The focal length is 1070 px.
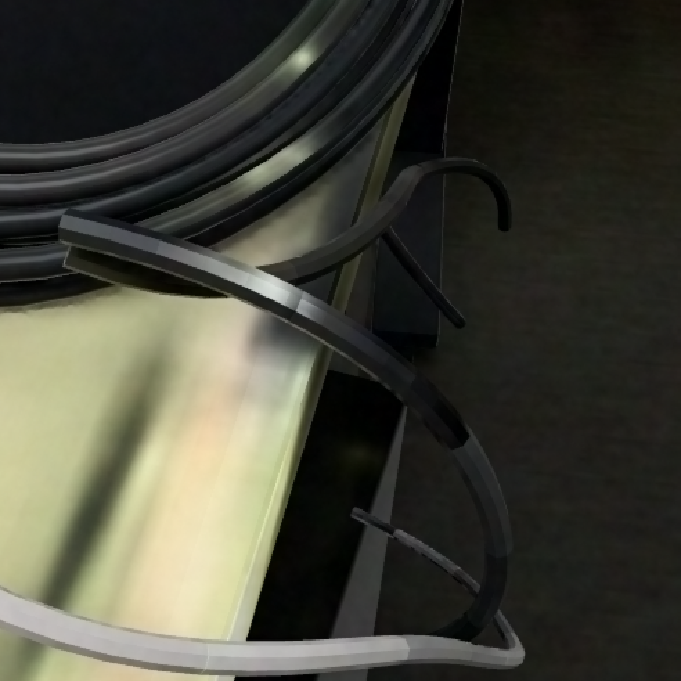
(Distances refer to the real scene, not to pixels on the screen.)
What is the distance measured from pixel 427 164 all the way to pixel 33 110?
10.7cm

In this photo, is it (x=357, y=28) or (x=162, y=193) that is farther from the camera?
(x=357, y=28)

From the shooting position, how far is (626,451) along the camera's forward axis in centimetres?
110.6

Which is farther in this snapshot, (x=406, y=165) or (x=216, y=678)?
(x=406, y=165)

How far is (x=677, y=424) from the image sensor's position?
1.125m

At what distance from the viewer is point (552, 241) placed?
1.262 meters

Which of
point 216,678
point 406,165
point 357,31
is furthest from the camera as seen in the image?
point 406,165

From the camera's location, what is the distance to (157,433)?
20.5 centimetres

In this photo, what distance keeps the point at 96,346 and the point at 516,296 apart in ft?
3.383

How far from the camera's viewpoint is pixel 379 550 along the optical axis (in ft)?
1.913

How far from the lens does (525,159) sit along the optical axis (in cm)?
133.6

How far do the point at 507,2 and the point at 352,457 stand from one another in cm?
118.5

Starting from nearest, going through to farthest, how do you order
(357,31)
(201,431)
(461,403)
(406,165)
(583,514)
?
(201,431) → (357,31) → (583,514) → (461,403) → (406,165)

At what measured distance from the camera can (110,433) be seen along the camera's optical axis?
20.5cm

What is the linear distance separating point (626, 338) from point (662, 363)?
0.047 metres

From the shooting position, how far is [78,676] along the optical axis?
0.588 feet

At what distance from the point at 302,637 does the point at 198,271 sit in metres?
0.310

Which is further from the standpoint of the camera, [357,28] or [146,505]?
[357,28]

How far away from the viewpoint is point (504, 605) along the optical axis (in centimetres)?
101.3

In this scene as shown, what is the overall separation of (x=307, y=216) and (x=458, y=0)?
873 mm

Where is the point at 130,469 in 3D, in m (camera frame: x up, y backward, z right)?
(-0.024, -0.201, -0.039)

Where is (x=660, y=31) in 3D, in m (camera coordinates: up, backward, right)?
(0.427, -1.477, 0.442)

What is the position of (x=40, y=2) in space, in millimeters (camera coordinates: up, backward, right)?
(81, -253, -72)
